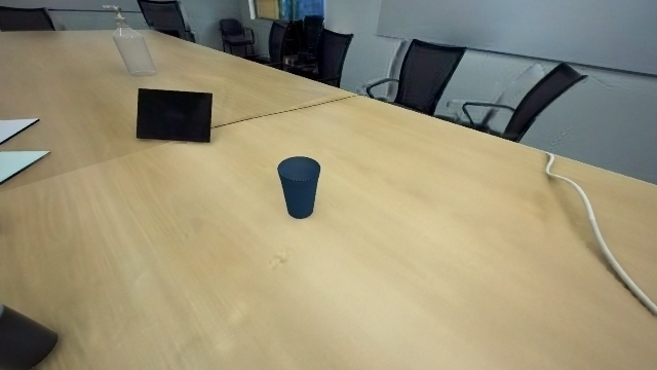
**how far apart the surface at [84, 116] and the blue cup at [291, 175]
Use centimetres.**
91.9

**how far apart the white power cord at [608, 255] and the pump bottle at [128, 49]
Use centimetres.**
196.8

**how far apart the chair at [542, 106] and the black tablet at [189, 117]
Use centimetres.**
162.7

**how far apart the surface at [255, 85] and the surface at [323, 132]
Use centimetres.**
66.9

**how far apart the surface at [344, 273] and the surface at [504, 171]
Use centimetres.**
63.9

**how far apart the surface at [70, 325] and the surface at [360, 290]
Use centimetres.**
42.6

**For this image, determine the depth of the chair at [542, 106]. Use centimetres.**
113.8

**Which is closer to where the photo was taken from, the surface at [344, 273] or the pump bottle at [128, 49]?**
surface at [344, 273]

